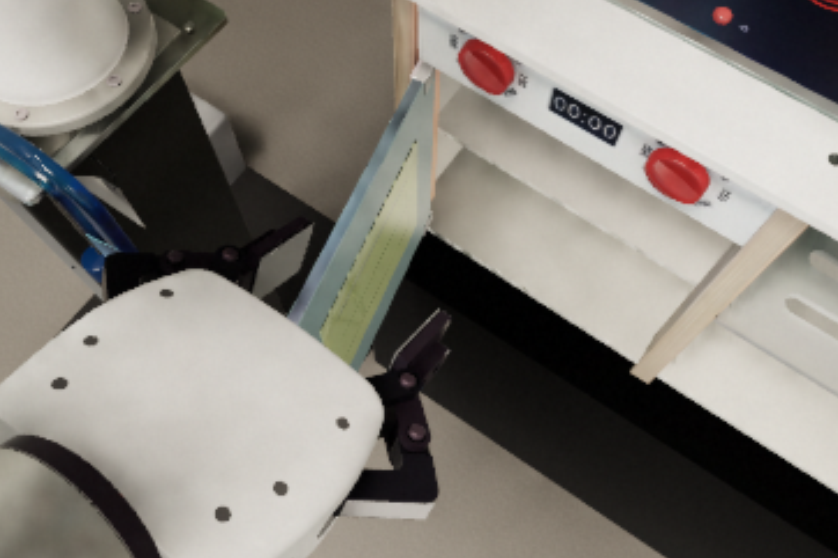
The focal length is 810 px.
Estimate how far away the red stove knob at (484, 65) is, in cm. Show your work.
Real size ≈ 3.8 cm
Endpoints: (460, 50), (511, 83)
Size in pixels = √((511 - 460)² + (83 - 50)²) = 61 px
Distance from the camera = focal length · real size / size in pixels = 810 · 3.8 / 61 = 50.5 cm
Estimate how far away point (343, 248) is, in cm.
51.4
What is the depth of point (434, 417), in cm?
116.8
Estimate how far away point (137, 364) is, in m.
0.264
